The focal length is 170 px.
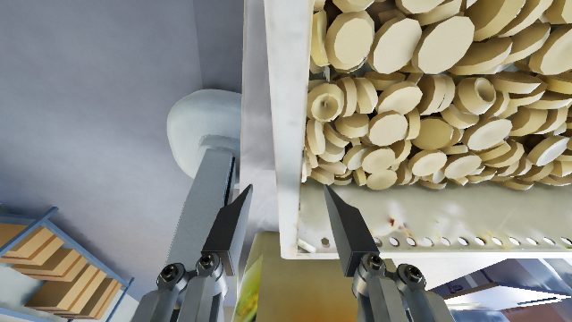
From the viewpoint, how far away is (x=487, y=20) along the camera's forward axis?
0.126m

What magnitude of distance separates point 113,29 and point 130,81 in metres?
0.225

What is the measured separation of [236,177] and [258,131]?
68.4 cm

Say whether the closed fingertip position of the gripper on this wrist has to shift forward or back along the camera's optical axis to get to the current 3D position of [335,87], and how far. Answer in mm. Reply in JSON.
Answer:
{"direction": "forward", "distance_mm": 21}

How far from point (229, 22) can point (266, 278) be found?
3.156 ft

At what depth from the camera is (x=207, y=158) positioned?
705 mm

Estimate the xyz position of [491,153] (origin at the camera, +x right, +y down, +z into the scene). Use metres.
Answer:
(0.242, -0.009, 0.198)

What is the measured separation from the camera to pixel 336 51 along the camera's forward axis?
0.131m

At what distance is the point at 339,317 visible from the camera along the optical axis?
283mm

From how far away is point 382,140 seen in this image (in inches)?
7.16

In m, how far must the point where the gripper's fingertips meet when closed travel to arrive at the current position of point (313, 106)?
0.079

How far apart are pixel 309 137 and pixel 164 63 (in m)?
1.046

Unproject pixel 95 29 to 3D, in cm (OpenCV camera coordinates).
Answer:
(-86.7, -59.5, 76.3)

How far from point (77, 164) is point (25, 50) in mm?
780

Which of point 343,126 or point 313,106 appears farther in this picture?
point 343,126

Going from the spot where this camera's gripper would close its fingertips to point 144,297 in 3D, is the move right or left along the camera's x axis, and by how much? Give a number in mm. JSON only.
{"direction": "left", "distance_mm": 46}

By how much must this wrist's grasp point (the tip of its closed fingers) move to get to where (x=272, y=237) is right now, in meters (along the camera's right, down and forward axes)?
(-0.034, 0.156, 0.254)

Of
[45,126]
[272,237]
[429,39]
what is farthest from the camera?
[45,126]

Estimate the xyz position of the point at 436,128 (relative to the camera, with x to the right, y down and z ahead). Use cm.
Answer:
(16.7, -3.6, 18.6)

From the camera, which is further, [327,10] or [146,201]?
[146,201]

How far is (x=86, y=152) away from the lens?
1.194 meters

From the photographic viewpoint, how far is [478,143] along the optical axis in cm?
18.5

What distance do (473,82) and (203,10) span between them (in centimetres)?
96.0

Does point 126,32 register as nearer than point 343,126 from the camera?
No

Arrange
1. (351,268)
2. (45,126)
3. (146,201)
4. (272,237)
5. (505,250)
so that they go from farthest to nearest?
(146,201)
(45,126)
(272,237)
(505,250)
(351,268)

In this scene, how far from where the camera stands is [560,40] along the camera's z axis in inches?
4.98

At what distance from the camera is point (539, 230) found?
193 millimetres
